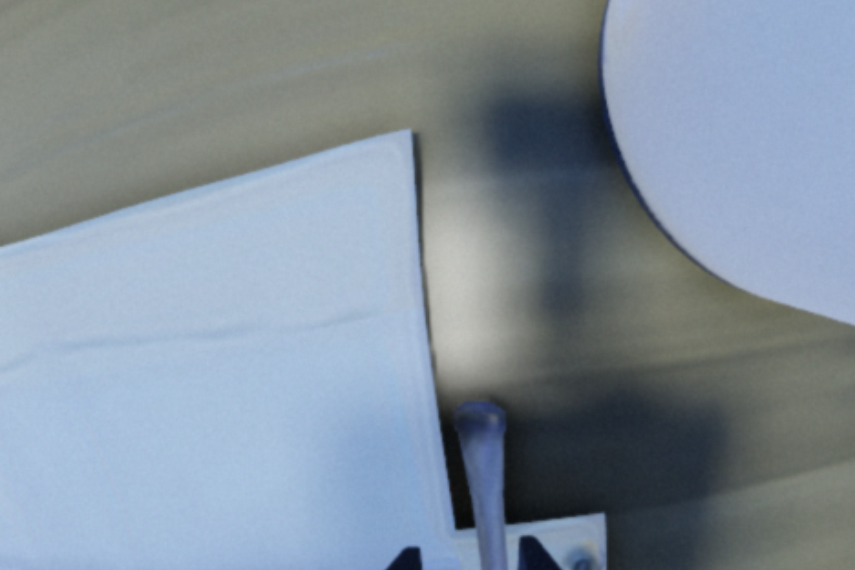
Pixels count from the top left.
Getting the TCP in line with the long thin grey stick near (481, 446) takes 3 millimetres to the right and 11 millimetres up.
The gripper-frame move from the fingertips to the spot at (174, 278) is 73 millimetres to the left, 53 millimetres up and 35 millimetres forward.
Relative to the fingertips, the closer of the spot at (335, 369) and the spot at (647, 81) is the spot at (335, 369).
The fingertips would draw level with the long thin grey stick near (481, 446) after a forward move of 30 millimetres.
